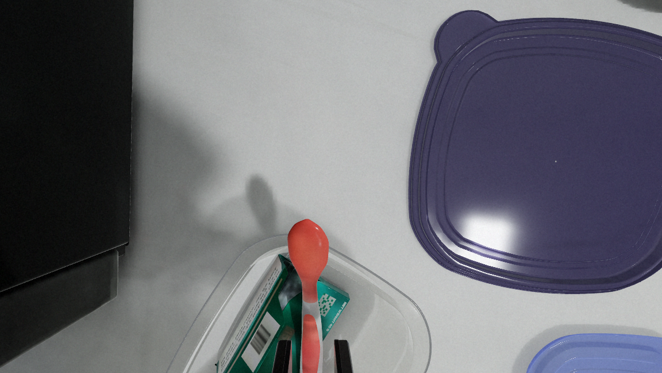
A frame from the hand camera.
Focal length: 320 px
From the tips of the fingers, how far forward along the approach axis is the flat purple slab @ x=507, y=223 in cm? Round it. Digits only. 8
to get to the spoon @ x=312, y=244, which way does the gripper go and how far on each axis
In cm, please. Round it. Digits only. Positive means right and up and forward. 0, 5, 2
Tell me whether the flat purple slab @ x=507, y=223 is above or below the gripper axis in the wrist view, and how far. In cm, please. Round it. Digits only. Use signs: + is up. 4
